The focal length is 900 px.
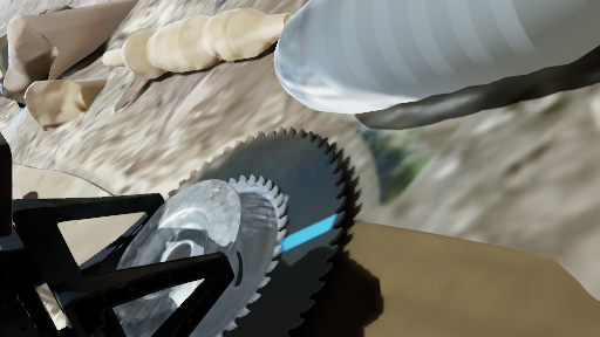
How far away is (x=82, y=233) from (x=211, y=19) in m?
0.166

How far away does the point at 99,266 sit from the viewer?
49.3 centimetres

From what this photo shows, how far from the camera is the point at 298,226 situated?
0.432m

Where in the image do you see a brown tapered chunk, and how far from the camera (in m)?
(60,49), 0.834 m

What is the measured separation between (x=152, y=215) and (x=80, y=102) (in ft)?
1.006

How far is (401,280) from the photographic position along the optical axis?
0.370m

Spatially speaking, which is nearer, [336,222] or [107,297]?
[107,297]

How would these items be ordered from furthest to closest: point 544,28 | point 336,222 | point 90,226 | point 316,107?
point 90,226 → point 316,107 → point 336,222 → point 544,28

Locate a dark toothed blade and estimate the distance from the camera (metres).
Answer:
(306, 179), 0.450 metres

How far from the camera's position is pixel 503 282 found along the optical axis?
332 millimetres

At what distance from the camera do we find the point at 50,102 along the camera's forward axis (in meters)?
0.785

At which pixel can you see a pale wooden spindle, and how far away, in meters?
(177,47), 0.623 meters

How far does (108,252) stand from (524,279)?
0.828ft

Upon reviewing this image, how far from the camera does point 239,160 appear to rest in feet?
1.658

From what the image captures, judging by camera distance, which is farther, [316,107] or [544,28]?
[316,107]

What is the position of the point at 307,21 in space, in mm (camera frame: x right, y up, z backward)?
(4, 69, -420)

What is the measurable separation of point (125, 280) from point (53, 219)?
10.8 centimetres

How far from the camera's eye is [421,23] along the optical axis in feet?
1.213

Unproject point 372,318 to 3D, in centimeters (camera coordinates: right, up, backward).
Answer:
(3.0, -6.2, -36.8)

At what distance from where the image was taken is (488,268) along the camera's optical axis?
0.342m
